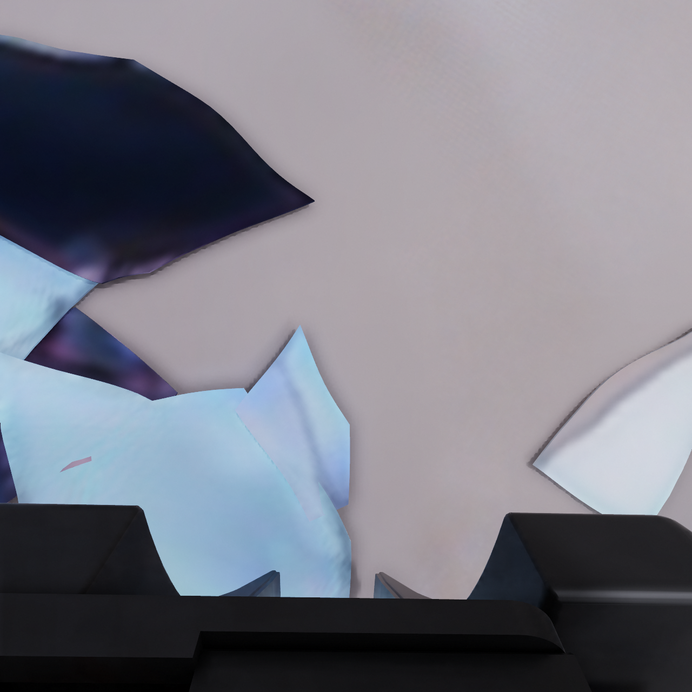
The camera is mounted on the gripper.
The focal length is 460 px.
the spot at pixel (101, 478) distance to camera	6.3 inches
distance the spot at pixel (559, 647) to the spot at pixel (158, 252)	6.8 inches
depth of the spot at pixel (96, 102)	7.1 inches
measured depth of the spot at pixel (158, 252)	6.8 inches
